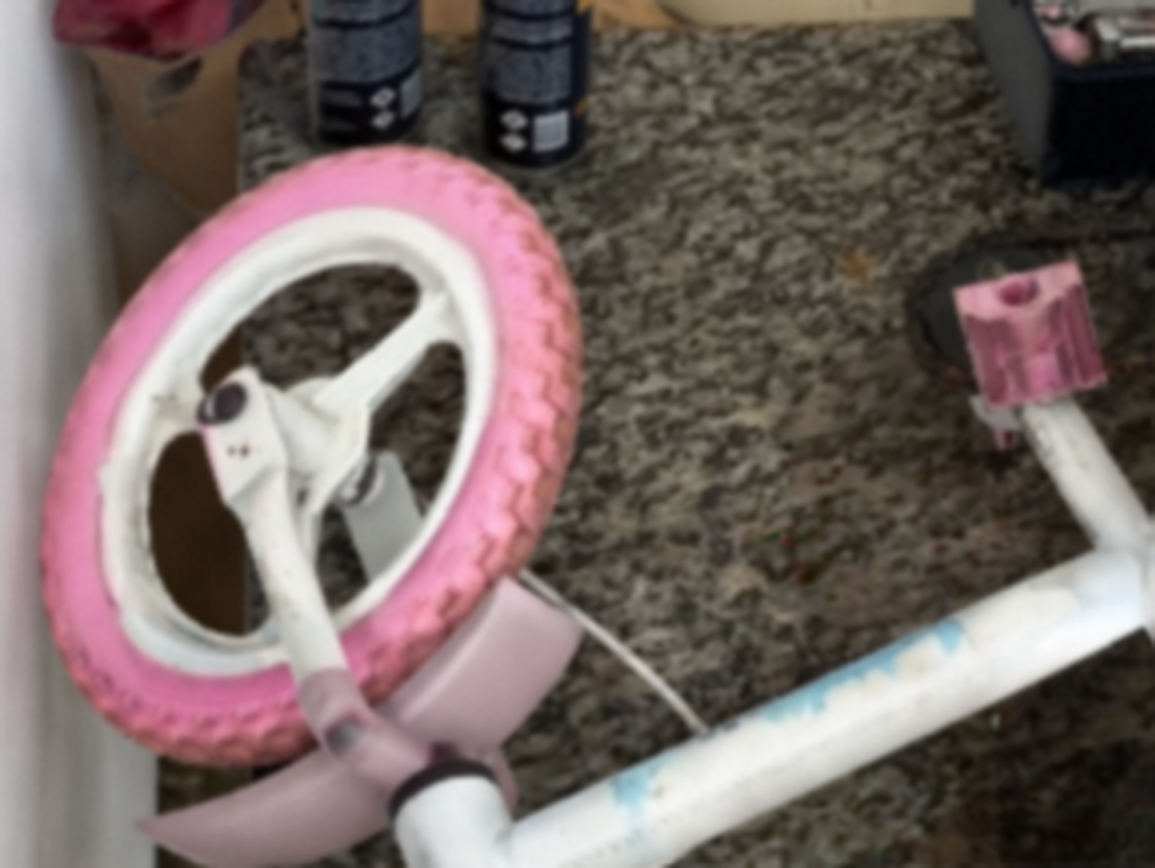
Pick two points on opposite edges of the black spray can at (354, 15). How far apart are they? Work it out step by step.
Actual size ≈ 5.4 cm
Edge pixels: (304, 18), (422, 12)
Apparent size = √((422 - 304)² + (18 - 12)²) = 118 px
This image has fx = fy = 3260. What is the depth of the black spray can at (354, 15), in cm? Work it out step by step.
Depth = focal length × actual size / apparent size = 3260 × 5.4 / 118 = 149.2 cm
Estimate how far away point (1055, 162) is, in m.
1.558
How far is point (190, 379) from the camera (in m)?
1.431
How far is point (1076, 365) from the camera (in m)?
1.211
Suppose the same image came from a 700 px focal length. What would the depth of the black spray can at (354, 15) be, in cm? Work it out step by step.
Depth = focal length × actual size / apparent size = 700 × 5.4 / 118 = 32.0 cm
